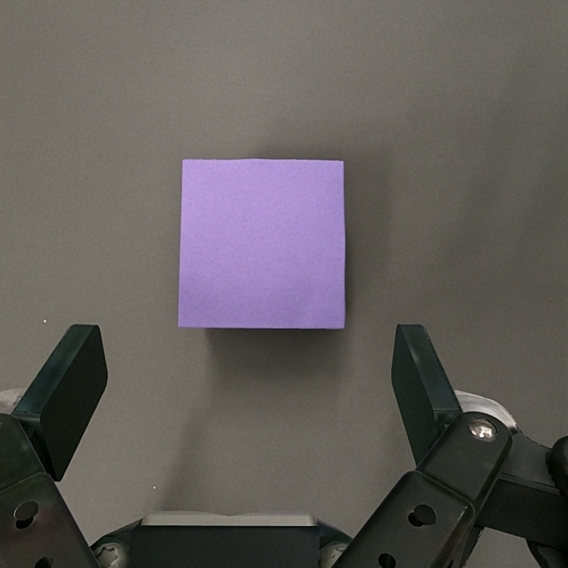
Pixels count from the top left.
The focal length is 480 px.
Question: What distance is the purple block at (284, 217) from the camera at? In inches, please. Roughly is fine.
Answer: About 7 inches

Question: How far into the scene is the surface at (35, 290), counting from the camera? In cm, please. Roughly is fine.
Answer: About 23 centimetres

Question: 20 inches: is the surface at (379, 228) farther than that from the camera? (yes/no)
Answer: No

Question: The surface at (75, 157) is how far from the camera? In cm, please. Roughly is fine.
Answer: About 24 centimetres

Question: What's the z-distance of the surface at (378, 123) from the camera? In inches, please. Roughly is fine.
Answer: About 10 inches

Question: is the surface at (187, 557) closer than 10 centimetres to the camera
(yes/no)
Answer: Yes

